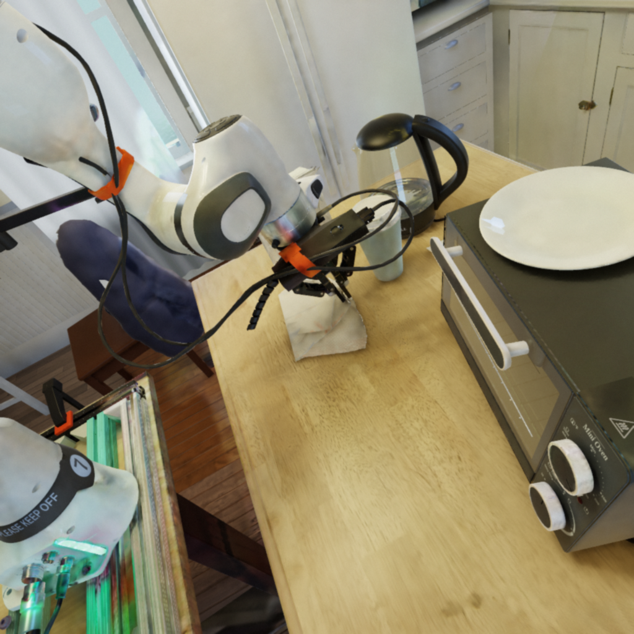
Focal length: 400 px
**Question:** Looking at this photo, what's the depth of the glass electric kettle near column 381, row 153 (millimetres)?
**Answer:** 717 mm

**Question:** Looking at this photo, what's the depth of the white plate near column 576, row 208 (millimetres)?
**Answer:** 446 mm

**Question:** Looking at this photo, what's the depth of the spot at column 355, row 527 (millimetres)?
**Answer:** 496 mm

**Question:** Looking at this photo, what's the depth of the spot at column 331, row 608 (millimetres)?
**Answer:** 448 mm

**Question:** Looking at this photo, what's the depth of the spot at column 365, row 109 (millimetres)?
**Answer:** 1745 mm

**Question:** Looking at this photo, what's the depth of the spot at column 223, row 373 (millimetres)?
**Answer:** 749 mm

**Question:** What is the distance between the camera and the spot at column 272, row 412 (millimetres)?
**Answer:** 653 mm

